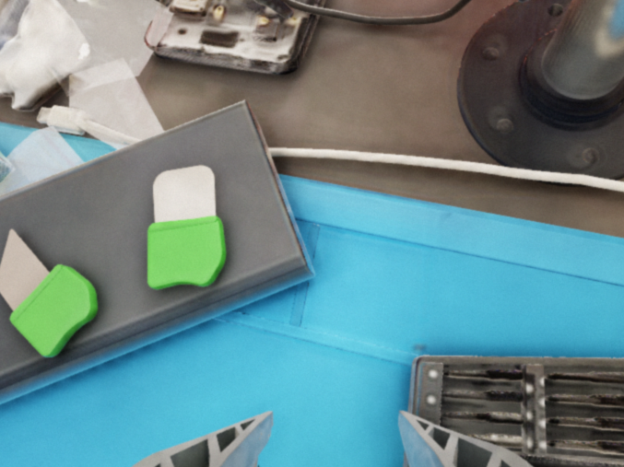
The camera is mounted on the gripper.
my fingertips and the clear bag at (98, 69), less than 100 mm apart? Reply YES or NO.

NO

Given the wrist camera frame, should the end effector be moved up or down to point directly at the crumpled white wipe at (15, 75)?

up

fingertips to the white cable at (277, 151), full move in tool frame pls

left 28 mm, up 92 mm, forward 71 mm

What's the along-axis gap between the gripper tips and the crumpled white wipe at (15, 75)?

approx. 87 mm

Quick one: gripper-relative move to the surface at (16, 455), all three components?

left 137 mm, down 38 mm, forward 42 mm

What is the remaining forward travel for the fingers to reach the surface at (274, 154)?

approx. 72 mm

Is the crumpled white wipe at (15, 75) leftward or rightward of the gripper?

left

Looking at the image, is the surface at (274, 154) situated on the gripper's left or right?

left

